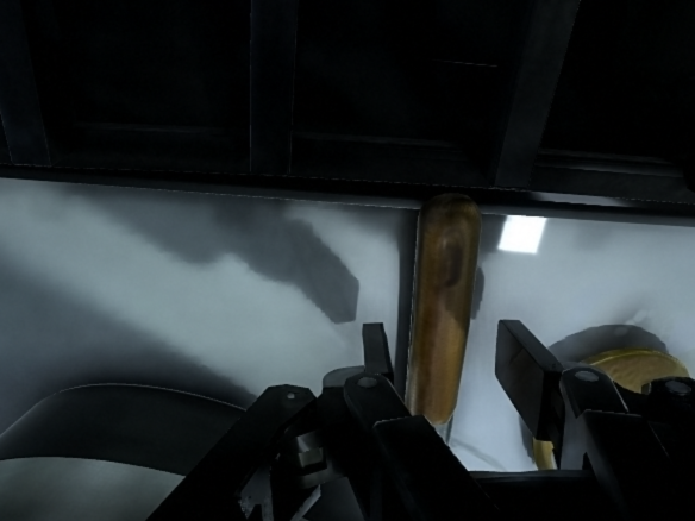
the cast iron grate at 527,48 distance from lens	4.2 in
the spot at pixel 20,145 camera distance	4.4 in
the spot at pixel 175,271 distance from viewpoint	6.6 in
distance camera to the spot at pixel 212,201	6.1 in
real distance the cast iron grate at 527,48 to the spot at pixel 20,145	4.7 in
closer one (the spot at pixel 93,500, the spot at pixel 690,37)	the spot at pixel 93,500
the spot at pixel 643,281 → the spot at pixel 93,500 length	7.7 in
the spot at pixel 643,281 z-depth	7.0 in
